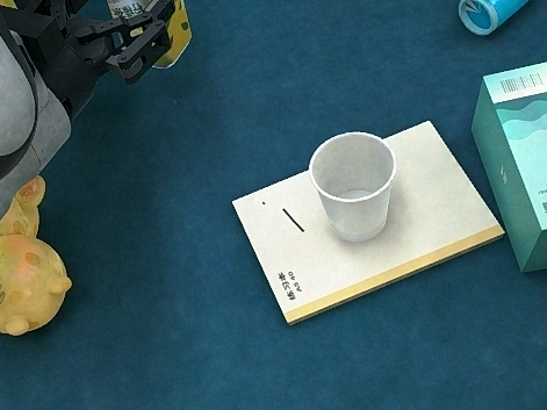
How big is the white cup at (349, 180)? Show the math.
Actual span ~ 9.6 cm
Endpoints: (338, 236), (360, 132)
Span in pixels = sqrt((360 - 338)**2 + (236 - 132)**2) = 106 px
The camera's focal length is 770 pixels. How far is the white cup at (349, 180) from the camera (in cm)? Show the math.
Depth = focal length * actual span / span in pixels = 770 * 9.6 / 106 = 69.7 cm
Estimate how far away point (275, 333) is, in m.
0.68
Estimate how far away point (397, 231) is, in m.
0.70
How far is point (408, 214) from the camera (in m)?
0.70
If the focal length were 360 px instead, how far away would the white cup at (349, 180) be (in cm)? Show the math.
Depth = focal length * actual span / span in pixels = 360 * 9.6 / 106 = 32.6 cm
